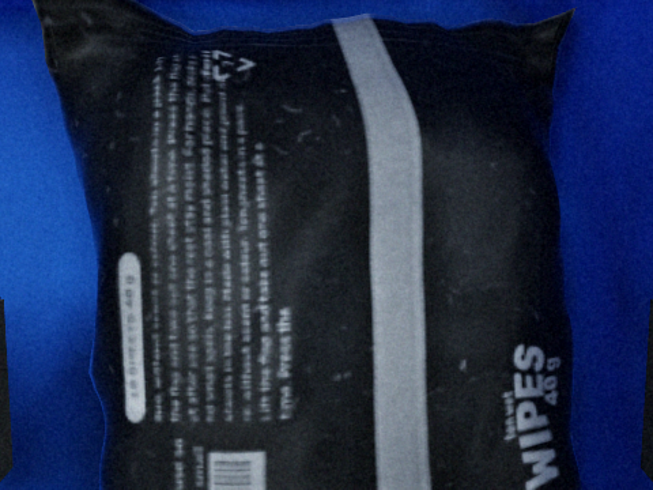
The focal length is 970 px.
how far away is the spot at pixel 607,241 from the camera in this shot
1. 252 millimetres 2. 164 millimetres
2

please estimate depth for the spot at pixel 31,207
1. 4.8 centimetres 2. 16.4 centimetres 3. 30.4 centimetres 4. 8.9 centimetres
2

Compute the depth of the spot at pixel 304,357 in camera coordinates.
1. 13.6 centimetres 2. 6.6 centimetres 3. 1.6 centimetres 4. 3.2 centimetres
1

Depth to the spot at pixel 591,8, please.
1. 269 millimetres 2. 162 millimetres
2

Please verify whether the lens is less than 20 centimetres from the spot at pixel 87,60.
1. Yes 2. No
1

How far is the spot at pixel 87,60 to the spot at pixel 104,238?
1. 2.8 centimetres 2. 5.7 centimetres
1

